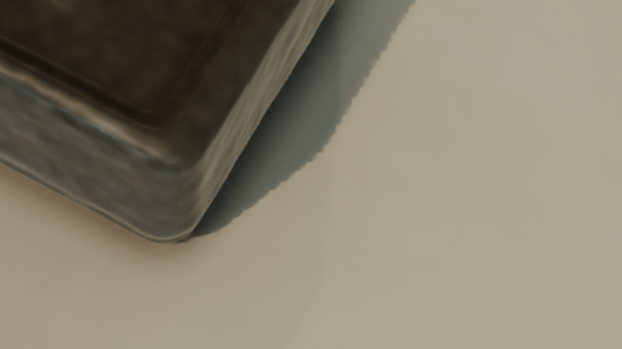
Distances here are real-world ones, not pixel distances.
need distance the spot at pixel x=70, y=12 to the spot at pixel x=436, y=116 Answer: 5.7 centimetres
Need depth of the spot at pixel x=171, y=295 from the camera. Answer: 60.7 centimetres
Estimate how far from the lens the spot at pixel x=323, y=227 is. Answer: 61.1 centimetres
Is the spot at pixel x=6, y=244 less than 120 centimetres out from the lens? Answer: Yes
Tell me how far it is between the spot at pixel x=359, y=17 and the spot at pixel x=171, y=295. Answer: 4.7 centimetres
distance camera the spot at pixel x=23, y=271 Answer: 60.7 centimetres
